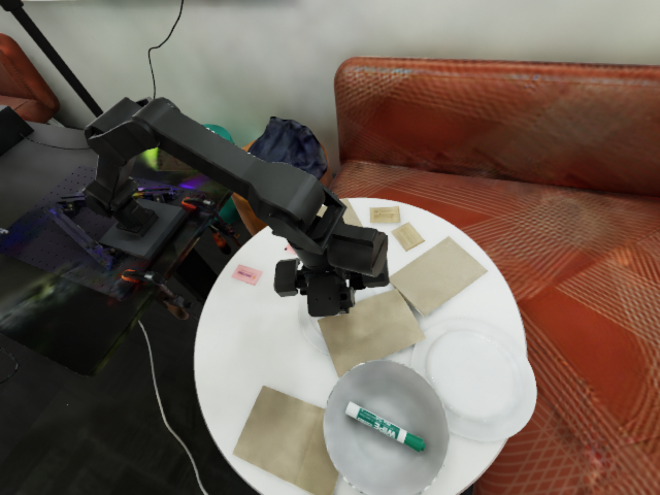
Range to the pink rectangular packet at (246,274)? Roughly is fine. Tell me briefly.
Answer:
The pink rectangular packet at (246,274) sits about 68 cm away.
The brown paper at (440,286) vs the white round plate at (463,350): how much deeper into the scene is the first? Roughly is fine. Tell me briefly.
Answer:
Estimated 8 cm.
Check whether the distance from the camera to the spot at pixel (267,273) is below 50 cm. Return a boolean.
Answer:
false
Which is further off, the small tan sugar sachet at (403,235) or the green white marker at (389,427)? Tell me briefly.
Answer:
I'd go with the small tan sugar sachet.
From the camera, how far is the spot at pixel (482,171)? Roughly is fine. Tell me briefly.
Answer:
Close to 110 cm.
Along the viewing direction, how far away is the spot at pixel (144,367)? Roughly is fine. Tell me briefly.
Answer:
Its depth is about 135 cm.
